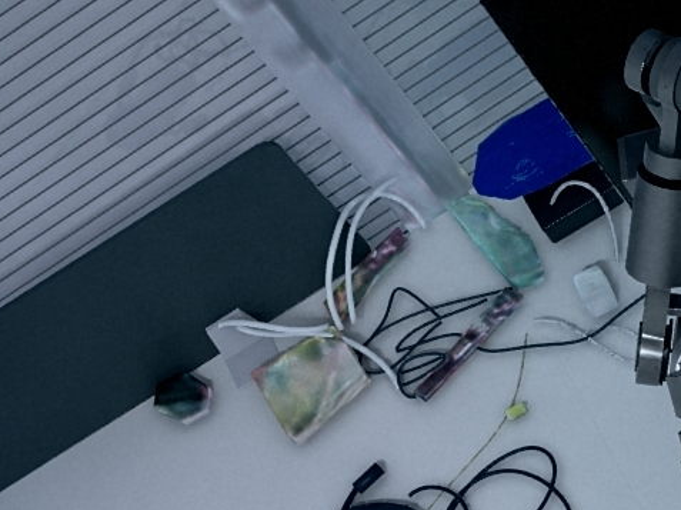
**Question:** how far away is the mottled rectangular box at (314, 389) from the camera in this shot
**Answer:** Approximately 2.41 m.

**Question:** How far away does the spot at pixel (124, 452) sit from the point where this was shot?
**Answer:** Approximately 2.51 m.

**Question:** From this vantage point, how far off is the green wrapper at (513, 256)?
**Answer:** 2.40 m.

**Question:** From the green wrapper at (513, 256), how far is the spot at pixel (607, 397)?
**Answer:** Approximately 0.19 m.

